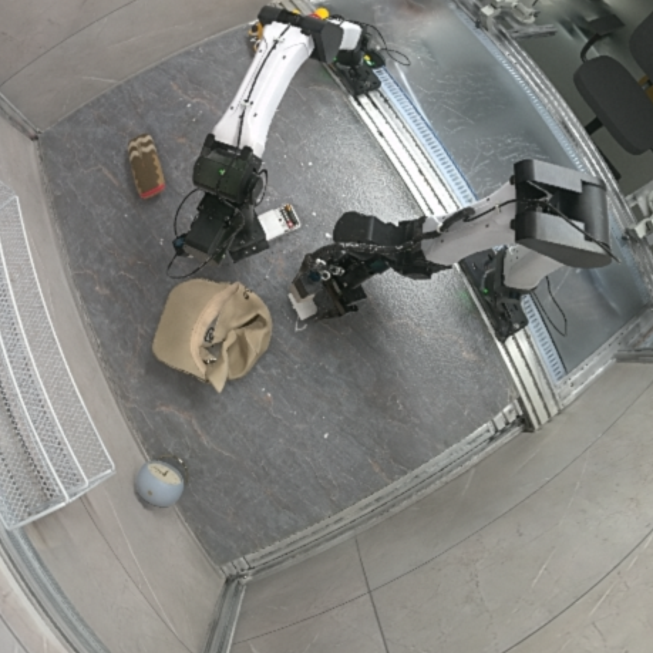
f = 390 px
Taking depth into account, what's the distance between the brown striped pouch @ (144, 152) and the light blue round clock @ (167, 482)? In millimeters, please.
651
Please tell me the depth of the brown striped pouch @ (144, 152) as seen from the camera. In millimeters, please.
706
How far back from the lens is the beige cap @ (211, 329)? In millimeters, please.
709
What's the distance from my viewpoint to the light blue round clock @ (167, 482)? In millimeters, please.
604
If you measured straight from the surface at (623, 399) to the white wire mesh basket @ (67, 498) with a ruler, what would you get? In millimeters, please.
895
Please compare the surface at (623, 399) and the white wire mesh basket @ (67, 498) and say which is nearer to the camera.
white wire mesh basket @ (67, 498)
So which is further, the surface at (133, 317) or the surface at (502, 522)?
surface at (133, 317)
